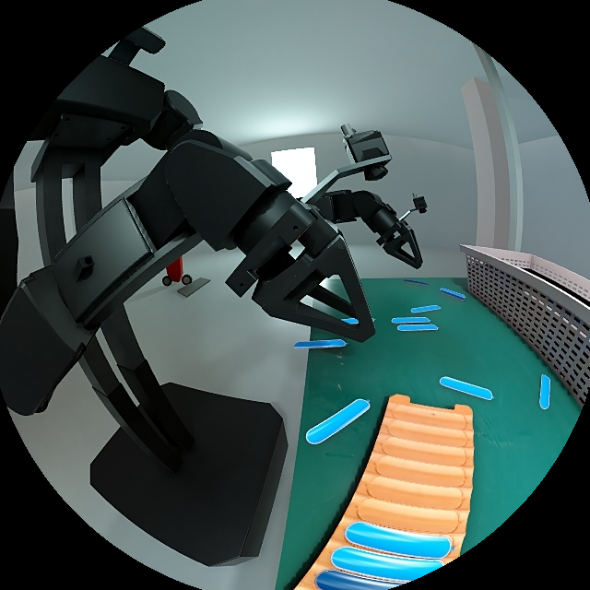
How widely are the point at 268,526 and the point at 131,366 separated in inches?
26.72

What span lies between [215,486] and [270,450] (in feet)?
0.671

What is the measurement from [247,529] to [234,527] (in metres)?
0.033

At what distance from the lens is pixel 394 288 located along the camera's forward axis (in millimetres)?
403

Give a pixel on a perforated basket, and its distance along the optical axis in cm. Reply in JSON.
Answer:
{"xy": [488, 278], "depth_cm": 27.2}

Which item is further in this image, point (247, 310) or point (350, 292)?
point (247, 310)

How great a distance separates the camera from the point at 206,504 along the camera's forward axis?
0.328 meters

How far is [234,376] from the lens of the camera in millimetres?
1187

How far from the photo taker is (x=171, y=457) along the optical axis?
41.1cm

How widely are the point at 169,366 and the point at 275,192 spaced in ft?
5.054

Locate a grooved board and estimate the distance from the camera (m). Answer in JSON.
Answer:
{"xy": [420, 481], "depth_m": 0.075}

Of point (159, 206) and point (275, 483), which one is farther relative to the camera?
point (275, 483)

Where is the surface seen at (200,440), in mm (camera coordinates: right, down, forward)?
(-309, 475, 537)

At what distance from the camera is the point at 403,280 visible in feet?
1.439

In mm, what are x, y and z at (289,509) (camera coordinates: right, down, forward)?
(-3, 127, 81)

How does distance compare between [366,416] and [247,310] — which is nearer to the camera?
[366,416]

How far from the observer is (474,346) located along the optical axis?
0.645 ft

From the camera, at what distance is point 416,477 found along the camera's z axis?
0.258 feet

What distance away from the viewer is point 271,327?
5.664ft

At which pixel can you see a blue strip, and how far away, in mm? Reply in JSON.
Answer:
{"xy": [357, 525], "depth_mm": 59}
